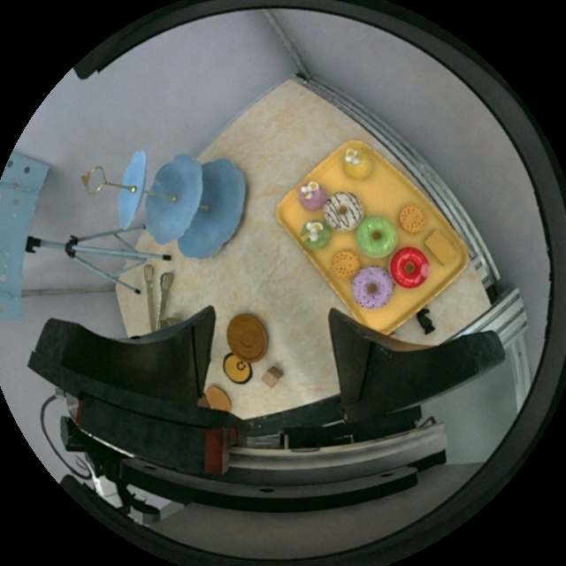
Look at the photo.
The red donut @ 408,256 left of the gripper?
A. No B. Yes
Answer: A.
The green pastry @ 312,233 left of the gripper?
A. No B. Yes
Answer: A.
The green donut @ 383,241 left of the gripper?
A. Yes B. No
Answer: B.
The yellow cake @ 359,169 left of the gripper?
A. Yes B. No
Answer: B.
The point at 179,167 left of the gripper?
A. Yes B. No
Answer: A.
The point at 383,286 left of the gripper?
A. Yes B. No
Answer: B.
